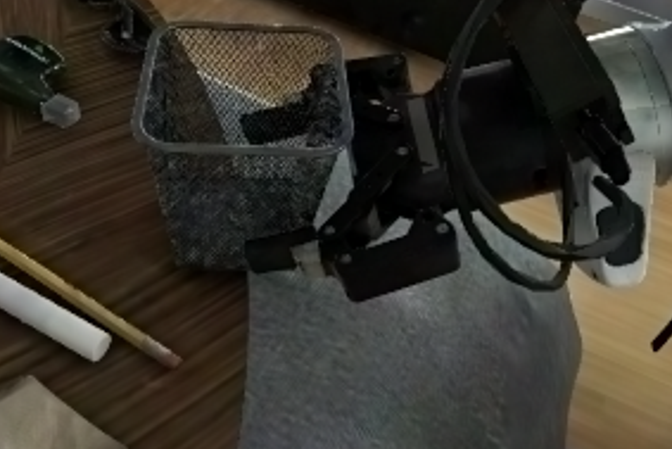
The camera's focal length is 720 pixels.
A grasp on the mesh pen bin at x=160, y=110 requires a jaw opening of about 3.6 in.
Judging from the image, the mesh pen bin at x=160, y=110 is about 5.3 in long.
